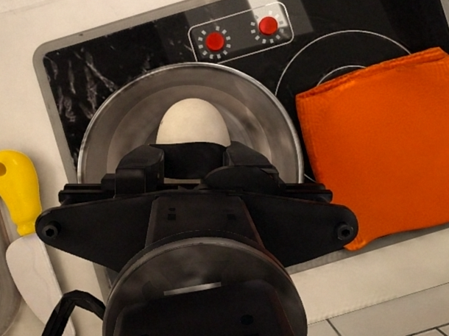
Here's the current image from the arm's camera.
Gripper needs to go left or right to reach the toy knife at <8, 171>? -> left
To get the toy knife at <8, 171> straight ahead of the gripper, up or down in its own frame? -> down
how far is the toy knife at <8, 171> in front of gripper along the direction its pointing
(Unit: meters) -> 0.045
